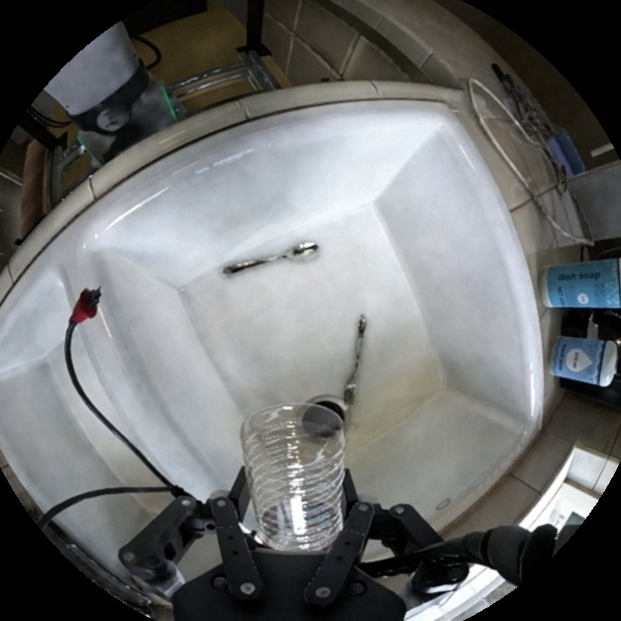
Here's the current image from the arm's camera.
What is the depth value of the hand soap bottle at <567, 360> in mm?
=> About 200 millimeters.
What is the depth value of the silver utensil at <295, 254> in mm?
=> About 407 millimeters.
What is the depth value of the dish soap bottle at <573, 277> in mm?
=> About 168 millimeters.
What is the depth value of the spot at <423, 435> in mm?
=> About 392 millimeters.
